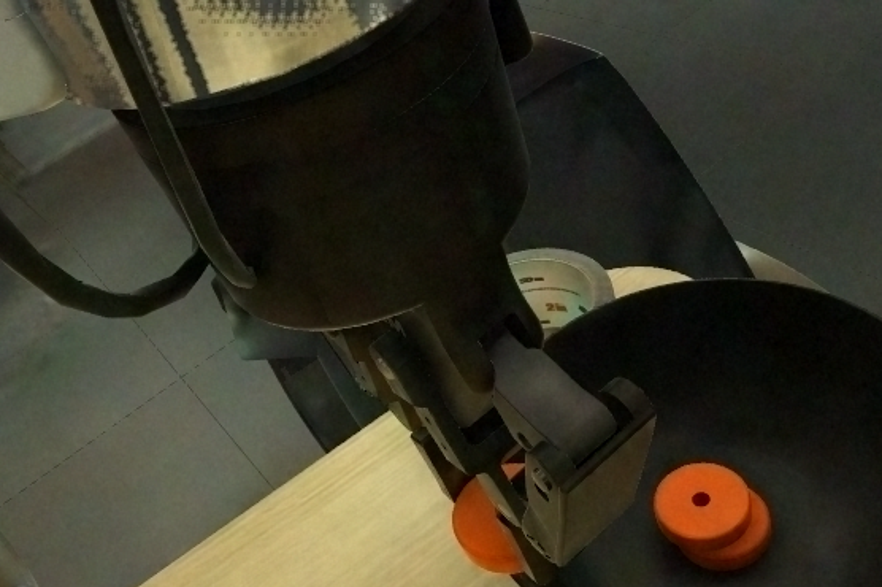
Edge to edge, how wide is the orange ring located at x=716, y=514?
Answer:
~37mm
